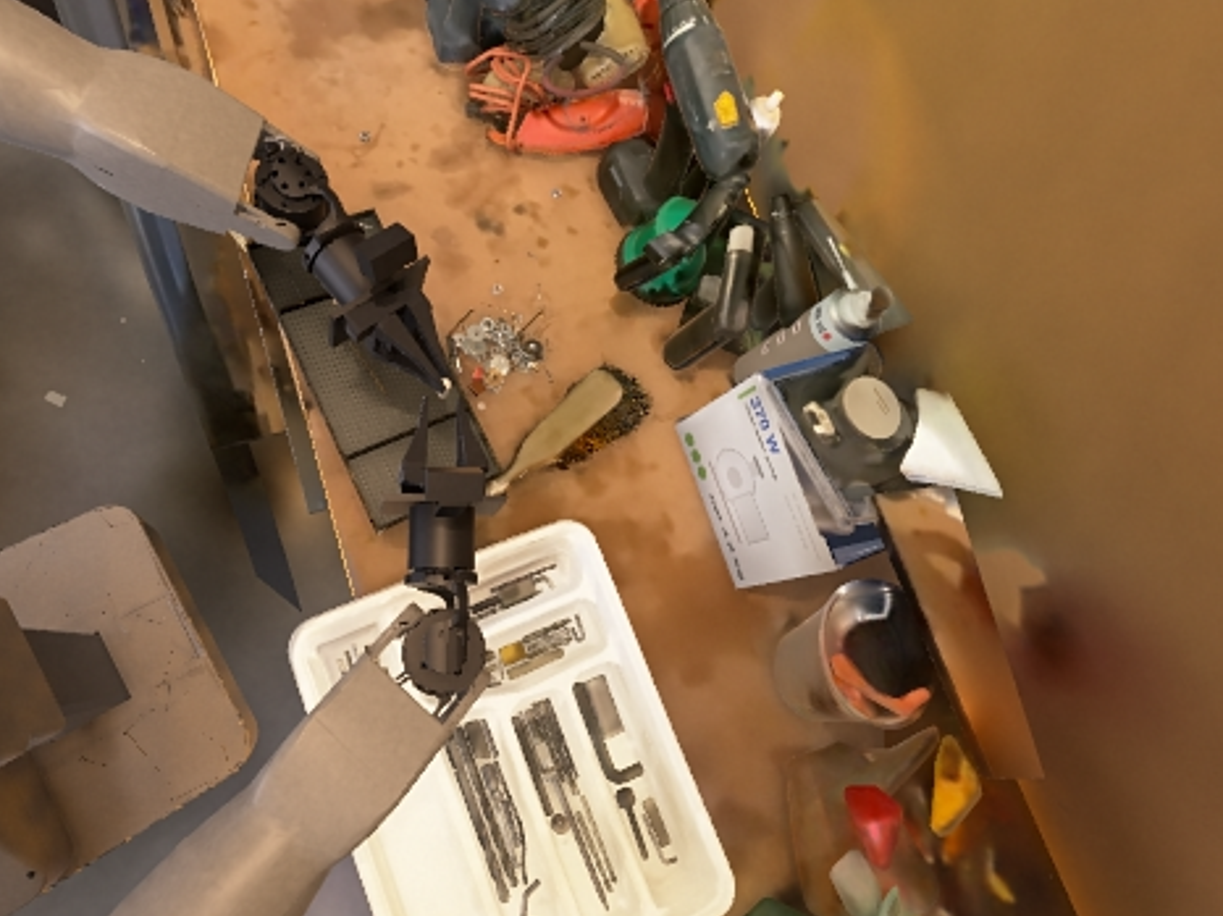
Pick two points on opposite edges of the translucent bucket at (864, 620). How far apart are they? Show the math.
True size ≈ 12.4 cm
Edges: (825, 603), (878, 726)
Size in the image = √((878 - 825)² + (726 - 603)²) = 134 px
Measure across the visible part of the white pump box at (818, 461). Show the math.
True size ≈ 29.0 cm
Edges: (706, 507), (957, 407)
Size in the image = √((957 - 706)² + (507 - 407)²) = 270 px
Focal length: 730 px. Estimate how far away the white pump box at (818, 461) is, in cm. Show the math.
Distance from the camera = focal length × true size / size in the image = 730 × 29.0 / 270 = 78.4 cm
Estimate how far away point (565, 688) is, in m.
0.738
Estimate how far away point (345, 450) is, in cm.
77.1
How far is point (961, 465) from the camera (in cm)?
68.2
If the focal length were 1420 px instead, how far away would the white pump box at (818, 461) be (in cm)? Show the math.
Distance from the camera = focal length × true size / size in the image = 1420 × 29.0 / 270 = 152.5 cm
